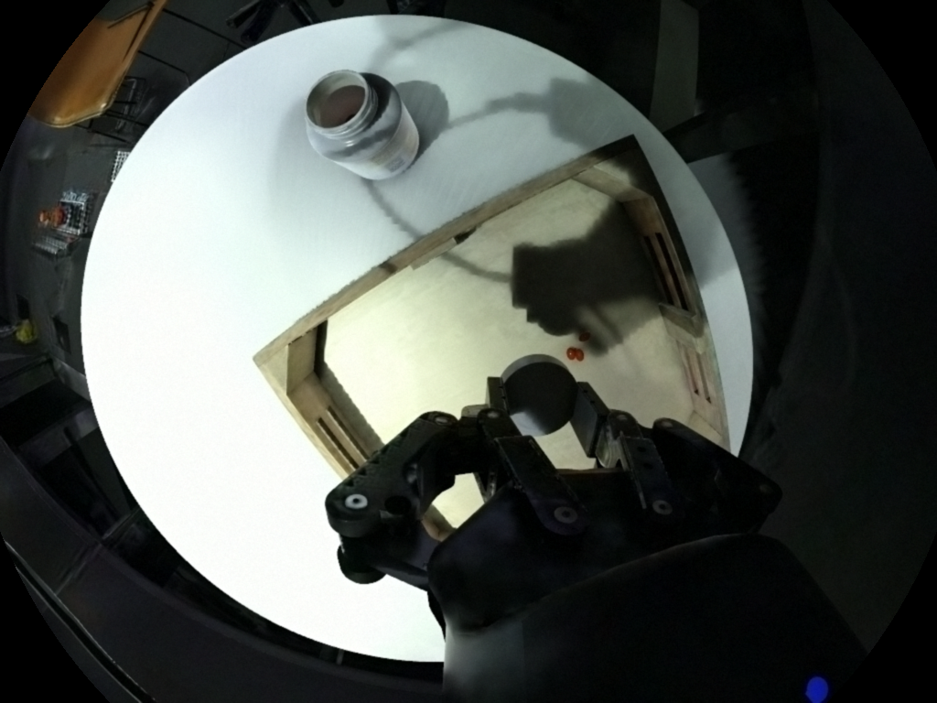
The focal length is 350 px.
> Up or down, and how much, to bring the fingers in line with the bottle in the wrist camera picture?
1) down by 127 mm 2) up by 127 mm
2
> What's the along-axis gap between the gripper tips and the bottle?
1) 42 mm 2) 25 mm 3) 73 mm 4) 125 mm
2
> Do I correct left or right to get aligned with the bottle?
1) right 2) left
2
